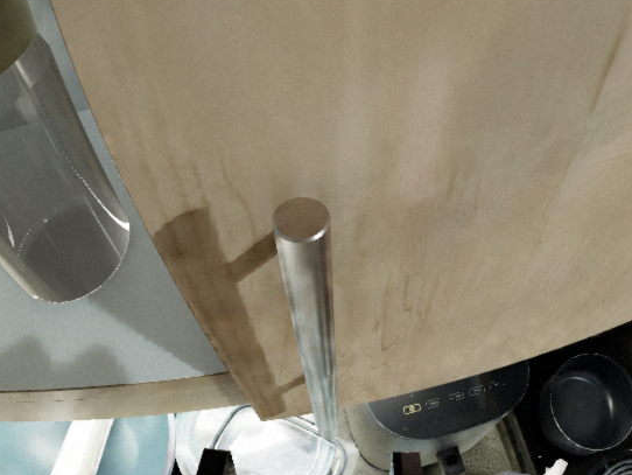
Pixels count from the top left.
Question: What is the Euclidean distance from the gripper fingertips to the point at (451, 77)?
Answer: 11.2cm

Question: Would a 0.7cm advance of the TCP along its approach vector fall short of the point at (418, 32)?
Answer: yes

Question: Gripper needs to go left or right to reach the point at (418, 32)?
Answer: right

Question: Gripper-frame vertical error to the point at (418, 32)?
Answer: 11.3cm up

